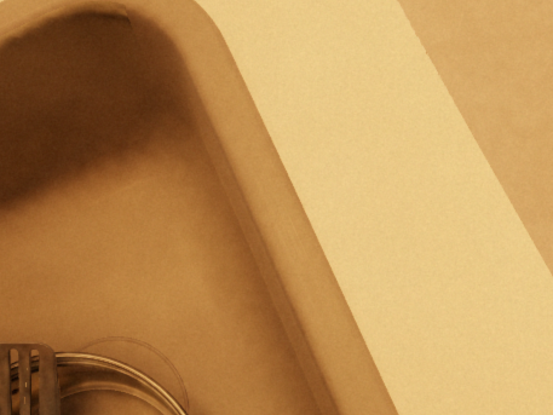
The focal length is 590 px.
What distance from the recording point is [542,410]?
13.6 centimetres

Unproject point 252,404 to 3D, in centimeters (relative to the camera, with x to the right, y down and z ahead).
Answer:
(-0.9, 7.2, 20.5)

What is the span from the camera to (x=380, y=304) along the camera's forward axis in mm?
148

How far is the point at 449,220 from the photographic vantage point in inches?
6.01

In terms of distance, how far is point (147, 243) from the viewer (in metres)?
0.228

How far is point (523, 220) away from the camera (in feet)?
2.731

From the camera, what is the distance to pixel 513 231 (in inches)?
5.91

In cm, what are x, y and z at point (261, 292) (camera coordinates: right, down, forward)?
(-0.5, 3.1, 20.6)

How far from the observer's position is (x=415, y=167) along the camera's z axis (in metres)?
0.158

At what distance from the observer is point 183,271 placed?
22.3 cm

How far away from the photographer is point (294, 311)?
0.478 ft
